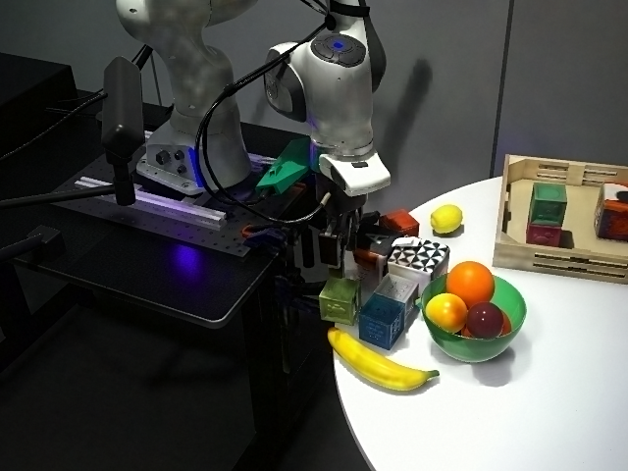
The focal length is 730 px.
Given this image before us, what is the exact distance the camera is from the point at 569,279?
4.046 feet

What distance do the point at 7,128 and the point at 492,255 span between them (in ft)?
3.546

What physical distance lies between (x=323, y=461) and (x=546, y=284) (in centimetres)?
85.5

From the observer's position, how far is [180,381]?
206.4cm

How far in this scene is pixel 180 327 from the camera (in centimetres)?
224.2

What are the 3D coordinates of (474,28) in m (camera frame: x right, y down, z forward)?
(0.439, -0.566, 1.997)

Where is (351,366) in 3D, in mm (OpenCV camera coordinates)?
(56, 193, 1072)

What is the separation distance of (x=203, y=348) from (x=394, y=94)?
37.70 inches

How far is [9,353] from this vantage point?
6.686ft

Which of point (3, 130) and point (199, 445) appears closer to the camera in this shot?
point (3, 130)

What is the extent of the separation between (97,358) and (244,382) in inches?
18.01

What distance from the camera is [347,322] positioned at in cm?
116.1

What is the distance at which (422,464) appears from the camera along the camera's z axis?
3.120 feet

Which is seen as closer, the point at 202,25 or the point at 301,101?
the point at 301,101

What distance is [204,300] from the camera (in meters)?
1.178

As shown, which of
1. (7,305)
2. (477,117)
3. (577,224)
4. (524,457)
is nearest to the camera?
(524,457)

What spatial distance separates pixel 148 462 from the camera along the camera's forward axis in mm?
1848
